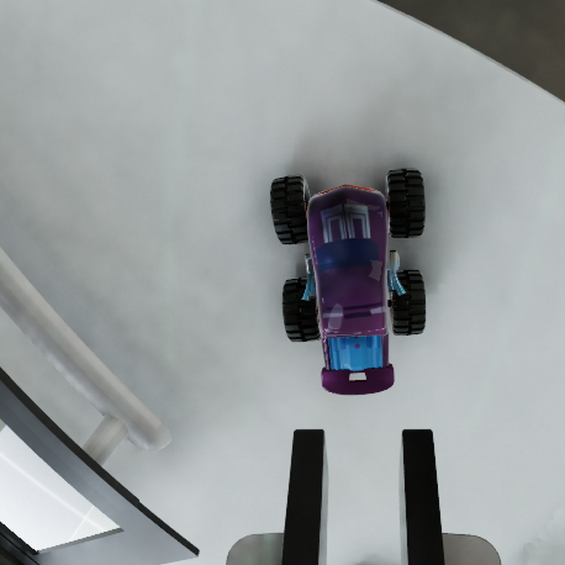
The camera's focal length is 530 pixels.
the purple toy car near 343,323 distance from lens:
6.5 in
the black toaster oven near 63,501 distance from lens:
8.7 in
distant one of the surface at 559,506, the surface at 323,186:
the surface at 559,506
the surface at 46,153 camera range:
8.2 in
